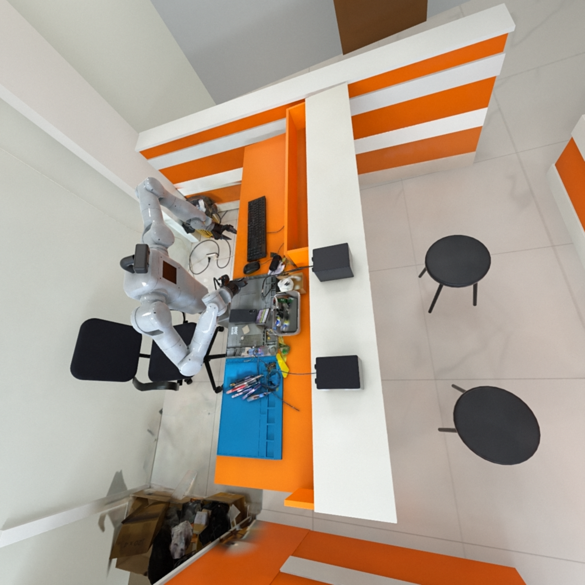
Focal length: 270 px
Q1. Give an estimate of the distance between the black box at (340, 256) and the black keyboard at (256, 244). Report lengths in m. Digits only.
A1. 0.68

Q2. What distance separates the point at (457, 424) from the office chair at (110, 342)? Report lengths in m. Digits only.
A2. 2.05

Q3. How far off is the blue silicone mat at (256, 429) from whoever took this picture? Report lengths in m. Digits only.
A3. 1.25

